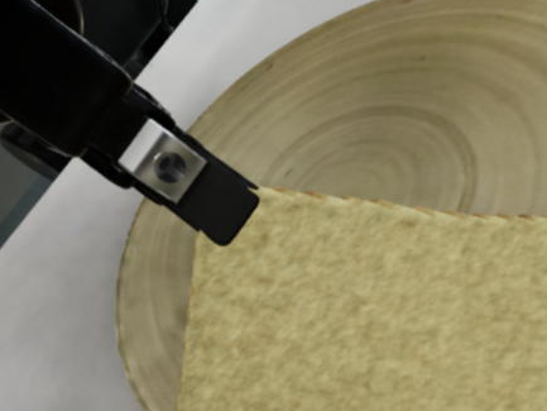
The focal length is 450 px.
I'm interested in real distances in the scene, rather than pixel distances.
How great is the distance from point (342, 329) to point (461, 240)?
3.9 centimetres

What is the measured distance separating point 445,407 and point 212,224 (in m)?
0.08

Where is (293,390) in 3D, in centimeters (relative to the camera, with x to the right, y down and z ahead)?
(0.6, 5.0, 11.7)

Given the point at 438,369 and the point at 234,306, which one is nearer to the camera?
the point at 438,369

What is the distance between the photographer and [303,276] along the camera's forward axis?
0.408ft

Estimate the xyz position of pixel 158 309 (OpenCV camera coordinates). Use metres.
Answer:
(-0.064, 0.059, 0.250)

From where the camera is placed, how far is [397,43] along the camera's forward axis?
292mm

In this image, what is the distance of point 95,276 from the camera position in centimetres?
33.6

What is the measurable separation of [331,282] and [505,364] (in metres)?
0.05

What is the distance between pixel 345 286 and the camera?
120 millimetres

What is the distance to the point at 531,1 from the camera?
9.63 inches

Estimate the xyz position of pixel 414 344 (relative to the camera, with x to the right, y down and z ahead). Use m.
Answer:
(0.037, 0.036, 0.111)

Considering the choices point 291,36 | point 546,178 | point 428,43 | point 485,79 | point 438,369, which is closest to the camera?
point 438,369

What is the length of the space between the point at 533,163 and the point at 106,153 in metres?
0.18

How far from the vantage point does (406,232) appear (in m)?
0.12

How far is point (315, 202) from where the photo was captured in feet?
0.42

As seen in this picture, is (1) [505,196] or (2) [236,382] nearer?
(2) [236,382]

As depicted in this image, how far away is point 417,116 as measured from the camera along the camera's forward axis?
25.7 cm

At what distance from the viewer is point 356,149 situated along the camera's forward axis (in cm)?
26.7

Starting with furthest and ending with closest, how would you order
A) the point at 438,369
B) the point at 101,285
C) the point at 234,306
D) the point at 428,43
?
the point at 101,285 > the point at 428,43 > the point at 234,306 > the point at 438,369

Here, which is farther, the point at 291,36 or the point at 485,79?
the point at 291,36

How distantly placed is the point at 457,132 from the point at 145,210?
0.658 feet

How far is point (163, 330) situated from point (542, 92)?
0.23 meters
